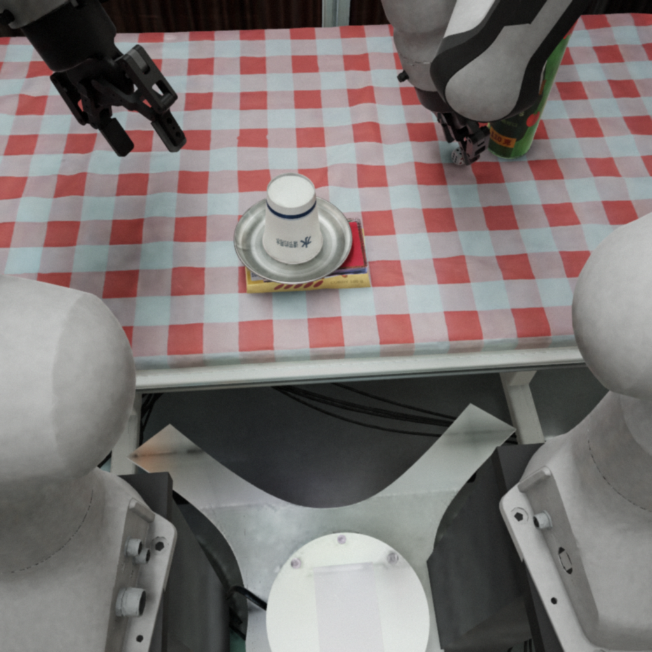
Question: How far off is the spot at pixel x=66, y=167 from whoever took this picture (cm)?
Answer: 89.5

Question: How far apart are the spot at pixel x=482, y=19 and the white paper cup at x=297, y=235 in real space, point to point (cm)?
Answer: 29.5

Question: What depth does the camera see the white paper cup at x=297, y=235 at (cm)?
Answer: 74.0

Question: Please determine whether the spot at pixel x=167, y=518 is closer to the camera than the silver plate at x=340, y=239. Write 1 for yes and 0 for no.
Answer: 1

